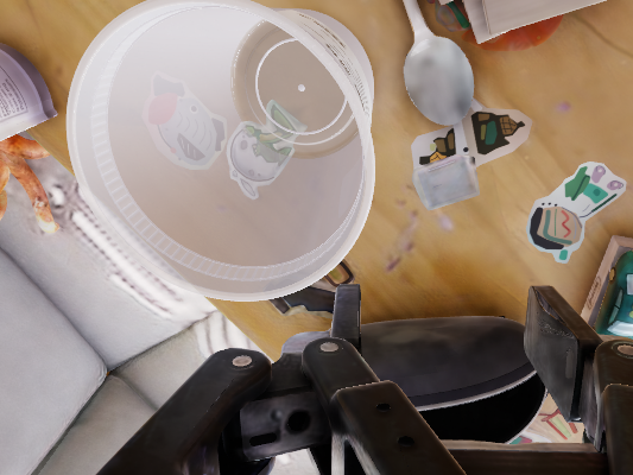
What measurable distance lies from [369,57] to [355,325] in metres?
0.21

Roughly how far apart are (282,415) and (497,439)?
0.932 feet

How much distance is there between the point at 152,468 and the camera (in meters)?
0.09

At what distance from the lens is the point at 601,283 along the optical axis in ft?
1.07

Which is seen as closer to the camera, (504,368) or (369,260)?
(504,368)

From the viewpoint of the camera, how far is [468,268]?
1.164 feet

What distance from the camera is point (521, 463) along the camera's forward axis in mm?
88

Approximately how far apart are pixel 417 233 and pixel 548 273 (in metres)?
0.09

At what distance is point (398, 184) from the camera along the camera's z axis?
0.34 m

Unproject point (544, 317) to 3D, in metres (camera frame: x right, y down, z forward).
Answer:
(0.060, 0.021, 0.142)

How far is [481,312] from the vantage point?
367mm

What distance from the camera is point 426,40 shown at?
29.5cm

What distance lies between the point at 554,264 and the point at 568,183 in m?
0.05

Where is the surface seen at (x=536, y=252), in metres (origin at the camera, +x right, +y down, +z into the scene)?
(0.137, 0.009, 0.340)

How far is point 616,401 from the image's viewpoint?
9.2cm

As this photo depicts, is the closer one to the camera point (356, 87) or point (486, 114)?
point (356, 87)
